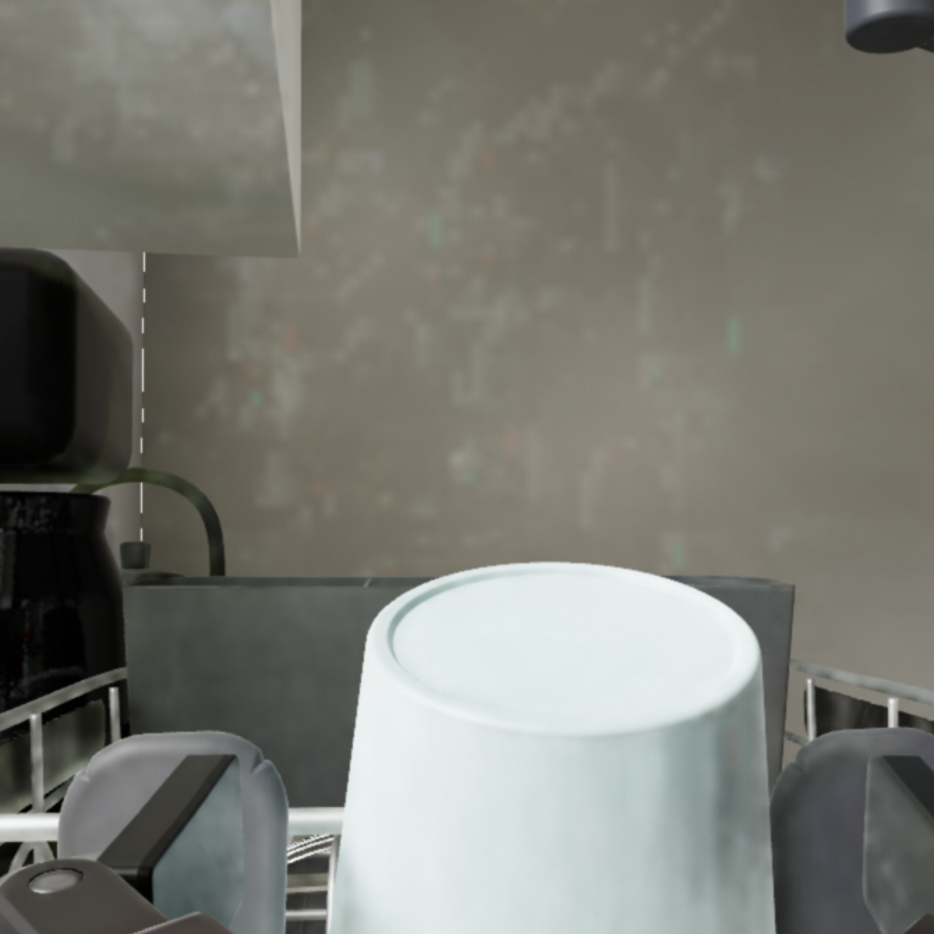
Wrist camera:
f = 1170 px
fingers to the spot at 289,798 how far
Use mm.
383 mm

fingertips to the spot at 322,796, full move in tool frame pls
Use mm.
left by 97 mm, down by 140 mm, forward by 340 mm

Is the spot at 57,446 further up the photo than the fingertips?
yes

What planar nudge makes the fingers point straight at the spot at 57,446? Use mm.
left by 227 mm, up by 15 mm

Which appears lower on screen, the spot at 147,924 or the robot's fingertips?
the spot at 147,924

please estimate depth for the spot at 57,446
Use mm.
557 mm

